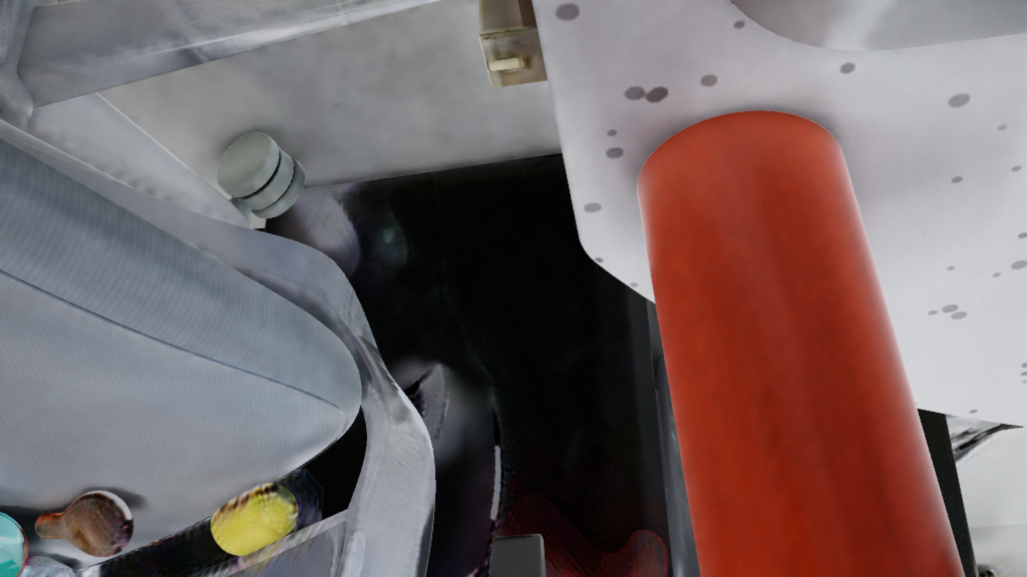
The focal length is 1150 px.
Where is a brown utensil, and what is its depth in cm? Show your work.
Pixel: (95, 526)
Endpoints: (77, 547), (97, 490)
Size in the image = √((97 − 77)² + (547 − 490)²) = 60 px
Real size ≈ 3.1 cm
Depth = focal length × real size / size in the image = 1150 × 3.1 / 60 = 59.4 cm
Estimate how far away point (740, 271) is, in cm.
16.6
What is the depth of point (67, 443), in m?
0.57
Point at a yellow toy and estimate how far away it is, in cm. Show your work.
Pixel: (247, 533)
Endpoints: (242, 494), (267, 544)
Size in the image = √((267 − 242)² + (544 − 494)²) = 56 px
Real size ≈ 3.3 cm
Depth = focal length × real size / size in the image = 1150 × 3.3 / 56 = 67.8 cm
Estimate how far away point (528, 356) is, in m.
0.94
